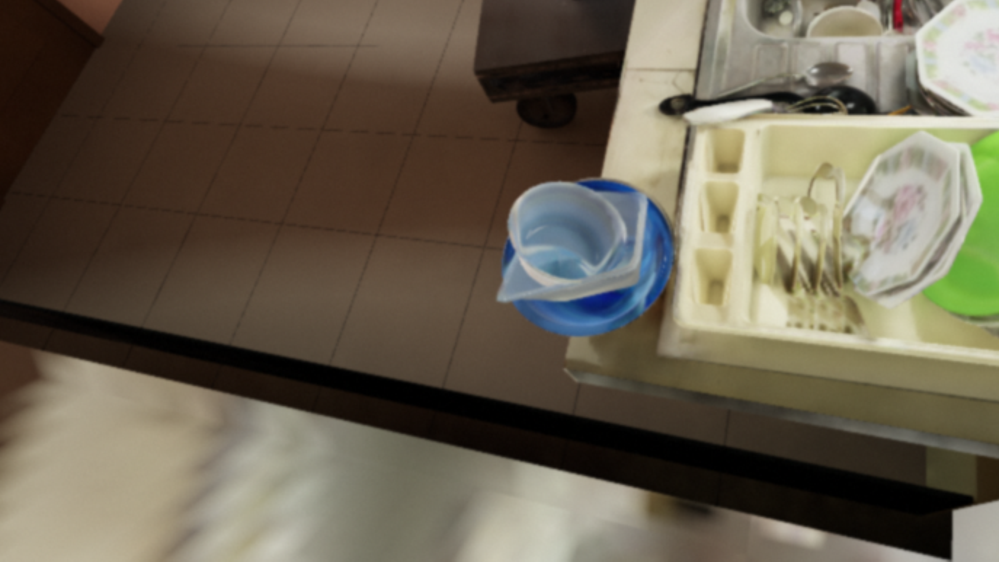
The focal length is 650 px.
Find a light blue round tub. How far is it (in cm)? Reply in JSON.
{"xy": [562, 217], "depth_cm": 82.2}
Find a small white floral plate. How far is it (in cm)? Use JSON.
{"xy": [916, 178], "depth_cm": 71.8}
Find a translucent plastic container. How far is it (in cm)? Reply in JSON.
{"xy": [519, 277], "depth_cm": 78.5}
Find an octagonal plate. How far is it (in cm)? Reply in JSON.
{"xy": [969, 60], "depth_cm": 79.6}
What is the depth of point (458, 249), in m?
2.00
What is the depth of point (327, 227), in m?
2.17
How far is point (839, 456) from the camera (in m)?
1.49
